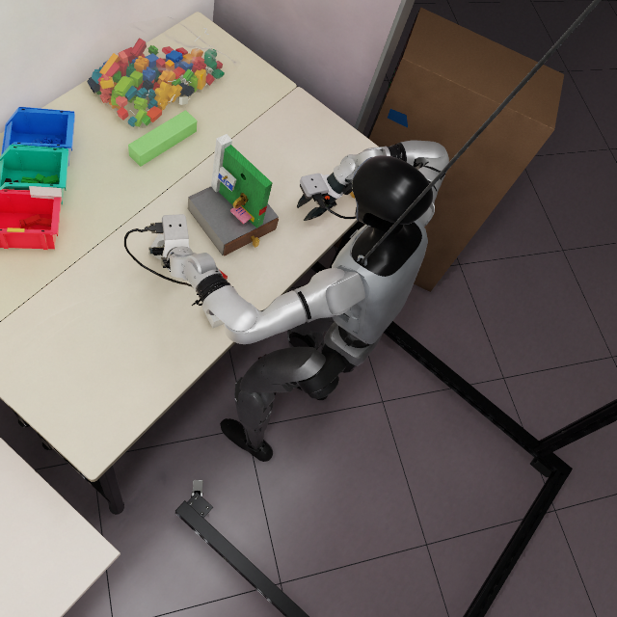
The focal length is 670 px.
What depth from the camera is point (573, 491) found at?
2305mm

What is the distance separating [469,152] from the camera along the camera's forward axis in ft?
6.306

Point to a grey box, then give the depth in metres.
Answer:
(215,216), 1.567 metres

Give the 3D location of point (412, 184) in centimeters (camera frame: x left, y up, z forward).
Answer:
(-17.7, 21.1, 114.1)

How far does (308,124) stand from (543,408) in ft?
4.449

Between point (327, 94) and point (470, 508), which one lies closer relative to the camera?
point (327, 94)

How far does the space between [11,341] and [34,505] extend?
346 mm

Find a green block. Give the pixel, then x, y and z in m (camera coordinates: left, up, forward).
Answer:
(171, 127), at (0.342, 0.450, 1.665)

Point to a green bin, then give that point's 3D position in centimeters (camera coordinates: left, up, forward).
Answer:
[41,163], at (62.1, 33.8, 155.9)

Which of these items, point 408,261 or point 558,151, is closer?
point 408,261

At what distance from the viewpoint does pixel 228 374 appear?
2250 mm

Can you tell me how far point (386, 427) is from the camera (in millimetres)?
2276

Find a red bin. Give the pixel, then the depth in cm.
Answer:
(12, 201), 148.5 cm

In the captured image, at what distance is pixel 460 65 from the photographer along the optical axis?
1785mm

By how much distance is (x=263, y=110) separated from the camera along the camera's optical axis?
1.806 metres

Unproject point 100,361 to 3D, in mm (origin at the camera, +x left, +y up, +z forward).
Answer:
(438, -111, 1413)

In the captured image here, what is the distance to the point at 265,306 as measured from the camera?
1546 mm

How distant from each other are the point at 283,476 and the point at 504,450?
783mm

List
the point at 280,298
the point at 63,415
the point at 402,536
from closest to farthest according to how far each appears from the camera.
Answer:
the point at 280,298 → the point at 63,415 → the point at 402,536

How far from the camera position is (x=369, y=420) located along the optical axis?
2275 millimetres

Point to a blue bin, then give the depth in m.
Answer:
[42,124], 1.603 m

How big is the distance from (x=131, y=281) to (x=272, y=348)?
34.78 inches
